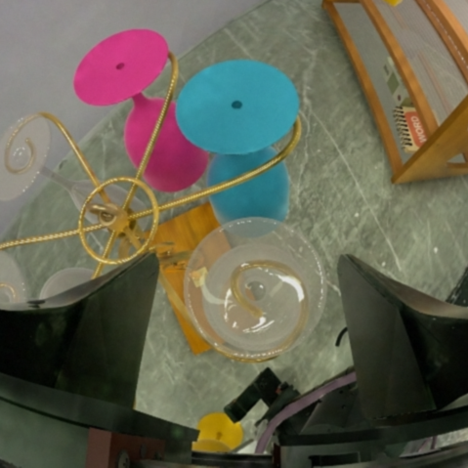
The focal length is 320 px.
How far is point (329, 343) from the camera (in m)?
0.466
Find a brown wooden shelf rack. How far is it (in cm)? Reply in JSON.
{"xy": [451, 142], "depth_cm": 36.7}
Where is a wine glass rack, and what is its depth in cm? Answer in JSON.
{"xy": [172, 233], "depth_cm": 48.8}
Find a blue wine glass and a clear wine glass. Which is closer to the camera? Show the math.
Blue wine glass: pixel (253, 97), depth: about 18.2 cm
Clear wine glass: pixel (244, 310), depth: about 14.8 cm
Comparison: 14.8 < 18.2
Closer: clear wine glass
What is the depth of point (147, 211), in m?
0.190
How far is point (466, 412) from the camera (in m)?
0.064
